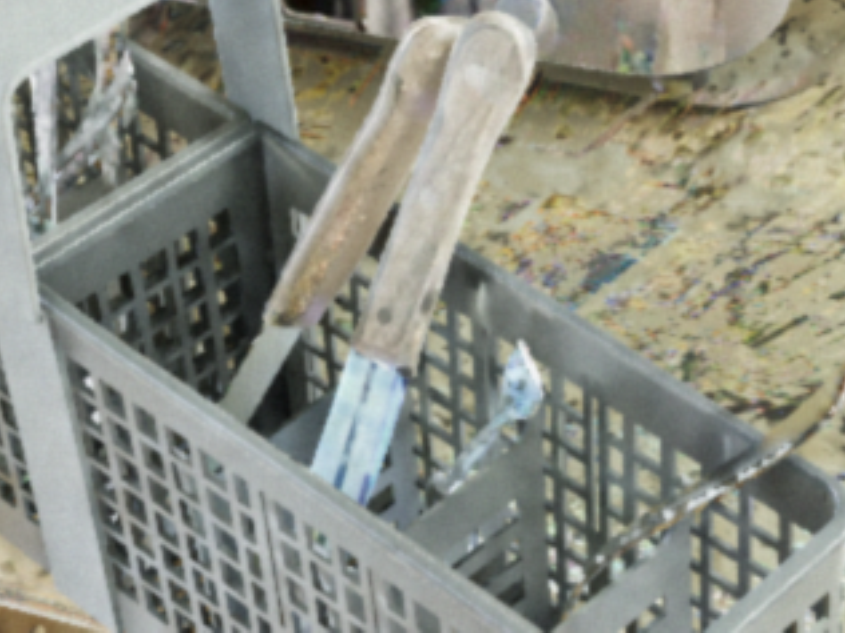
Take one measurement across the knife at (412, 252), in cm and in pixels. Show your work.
True size: about 1.9 cm
Edges: (386, 243), (448, 264)
Size in the image = sqrt((448 - 386)^2 + (264 - 243)^2) = 65 px
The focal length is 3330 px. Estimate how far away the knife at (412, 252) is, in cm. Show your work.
Distance from the camera = focal length * true size / size in the image = 3330 * 1.9 / 65 = 97.3 cm
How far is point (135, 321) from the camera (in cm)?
100.2
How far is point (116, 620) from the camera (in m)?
1.032
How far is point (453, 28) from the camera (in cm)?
92.3
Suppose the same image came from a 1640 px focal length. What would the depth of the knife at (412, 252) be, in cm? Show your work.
Distance from the camera = focal length * true size / size in the image = 1640 * 1.9 / 65 = 47.9 cm
